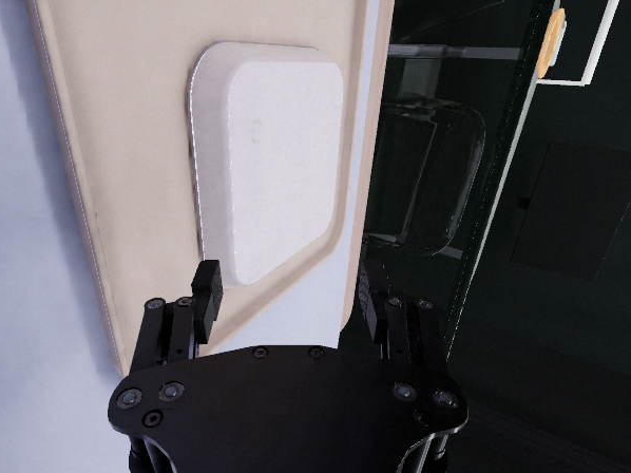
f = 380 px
gripper to the white dish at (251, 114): go left or go right? Format: JSON
=> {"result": "left"}
The point at (177, 112) and the point at (339, 118), which one is more close to the robot fingers? Format: JSON
=> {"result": "point at (177, 112)"}
if the hand moves 200 millimeters straight ahead, does it still fall short of the white dish
Format: JSON
=> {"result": false}
Distance of the point at (150, 16) from the gripper fingertips (millimetres)? Format: JSON
=> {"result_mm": 127}
